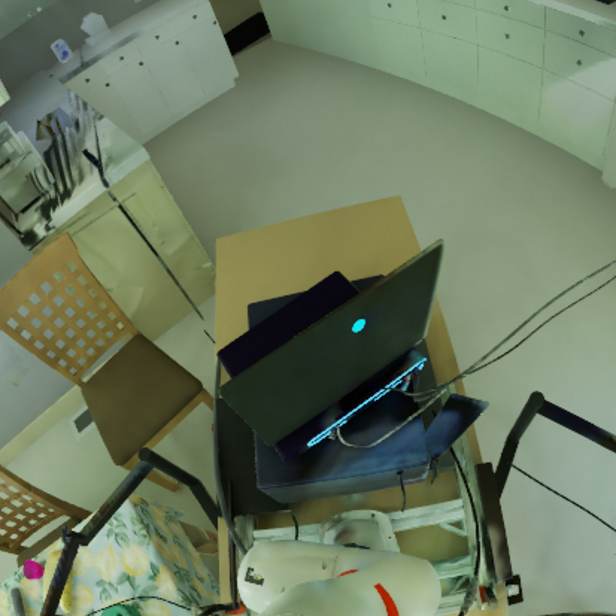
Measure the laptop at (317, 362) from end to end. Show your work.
Physical span ≈ 36.9 cm
Edge pixels: (239, 416), (438, 279)
Span in the image = √((438 - 239)² + (416 - 279)²) = 242 px
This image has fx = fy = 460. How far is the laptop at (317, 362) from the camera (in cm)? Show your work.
Distance = focal length · physical span / span in the image = 460 · 36.9 / 242 = 70.1 cm
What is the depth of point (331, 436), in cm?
76.8
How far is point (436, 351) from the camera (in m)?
1.03
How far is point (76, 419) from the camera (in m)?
2.21
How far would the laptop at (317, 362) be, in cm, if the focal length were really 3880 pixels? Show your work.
Distance = focal length · physical span / span in the image = 3880 · 36.9 / 242 = 591.6 cm
